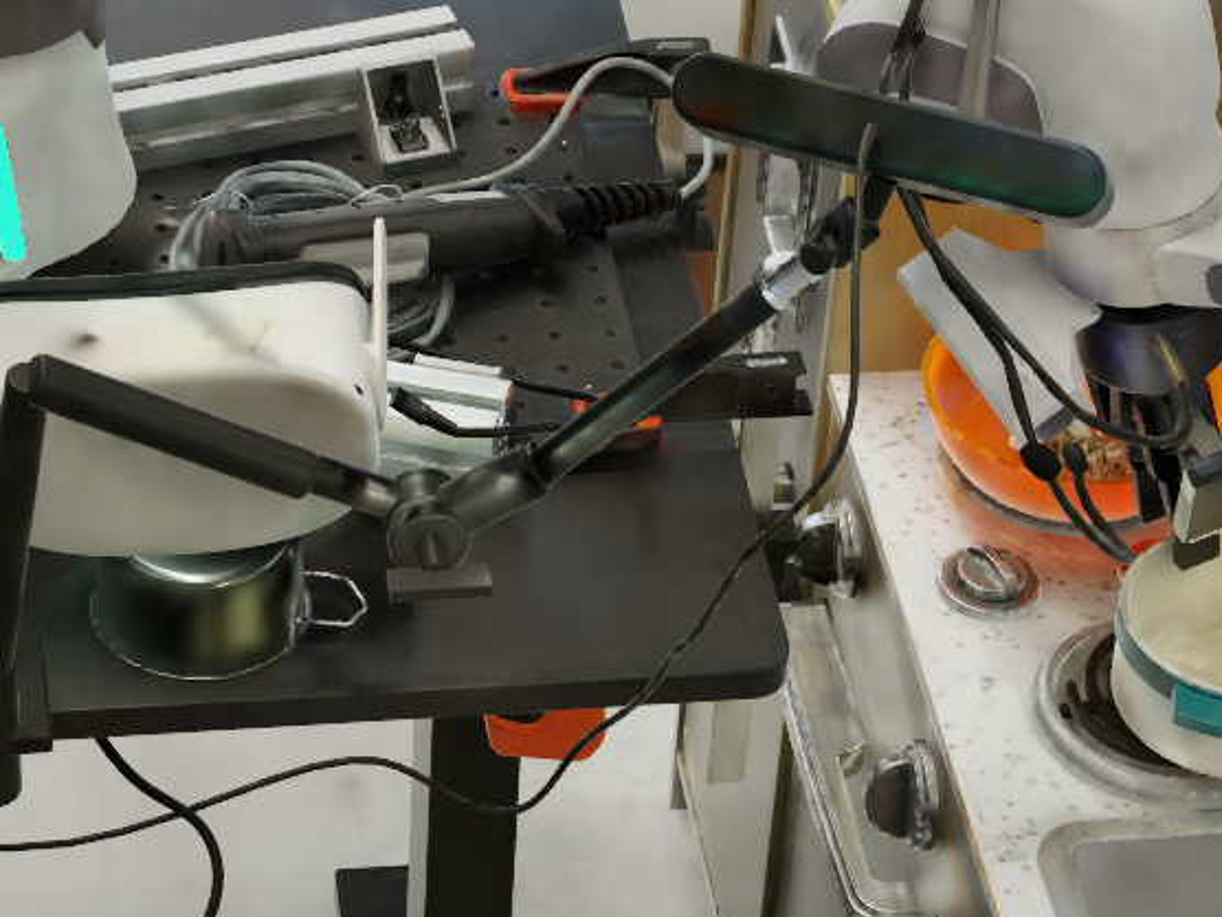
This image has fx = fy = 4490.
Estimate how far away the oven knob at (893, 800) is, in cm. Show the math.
Real size ≈ 4.2 cm
Opposite edges: (893, 754), (893, 837)
Size in pixels = 837 − 754 = 83 px
Depth = focal length × real size ÷ size in pixels = 4490 × 4.2 ÷ 83 = 227.2 cm
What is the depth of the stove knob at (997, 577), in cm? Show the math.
Real size ≈ 3.5 cm
Opposite edges: (958, 561), (1021, 587)
Size in pixels = √((1021 − 958)² + (587 − 561)²) = 68 px
Depth = focal length × real size ÷ size in pixels = 4490 × 3.5 ÷ 68 = 231.1 cm
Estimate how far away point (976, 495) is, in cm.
230.5
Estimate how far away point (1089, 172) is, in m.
1.698
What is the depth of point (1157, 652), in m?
2.194
